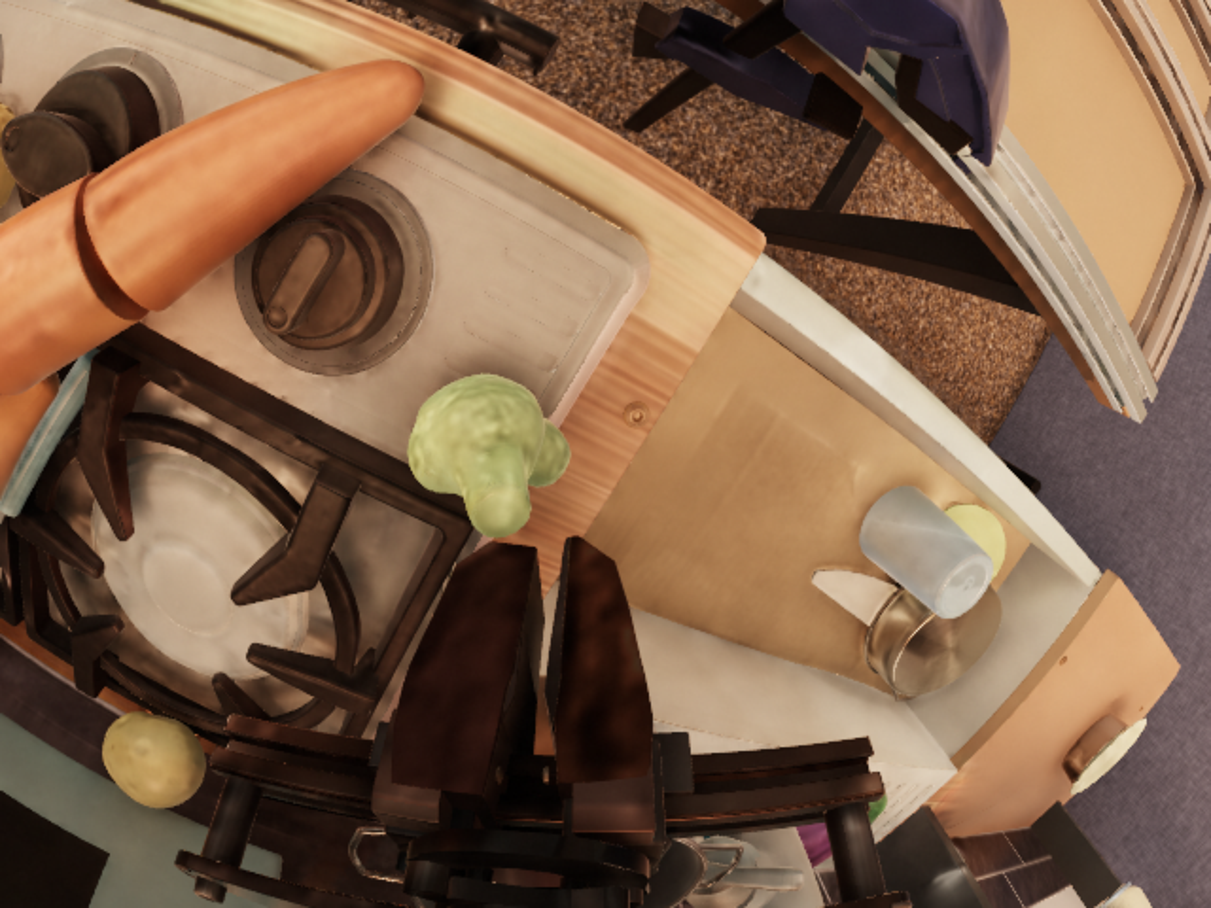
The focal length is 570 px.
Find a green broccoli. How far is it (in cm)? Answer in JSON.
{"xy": [489, 456], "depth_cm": 10.5}
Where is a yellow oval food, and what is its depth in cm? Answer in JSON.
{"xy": [169, 751], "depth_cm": 12.5}
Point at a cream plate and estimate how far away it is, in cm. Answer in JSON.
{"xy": [1090, 772], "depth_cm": 32.8}
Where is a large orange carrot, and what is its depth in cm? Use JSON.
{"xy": [70, 305], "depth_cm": 7.0}
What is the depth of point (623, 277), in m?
0.127
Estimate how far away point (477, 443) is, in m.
0.107
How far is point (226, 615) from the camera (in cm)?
13.5
